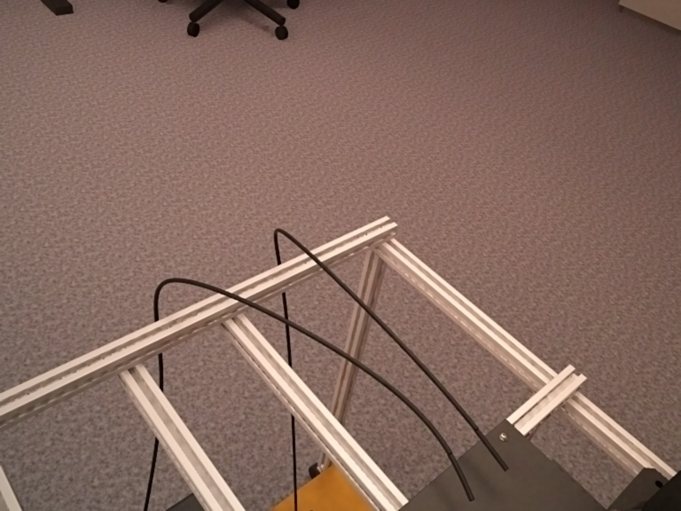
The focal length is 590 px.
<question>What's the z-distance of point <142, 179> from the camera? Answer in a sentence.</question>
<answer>The image puts point <142, 179> at a depth of 1.70 m.</answer>
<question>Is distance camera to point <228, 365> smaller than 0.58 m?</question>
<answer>No</answer>
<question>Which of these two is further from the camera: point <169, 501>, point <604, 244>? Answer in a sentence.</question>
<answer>From the camera's viewpoint, the farther of point <169, 501> and point <604, 244> is point <604, 244>.</answer>
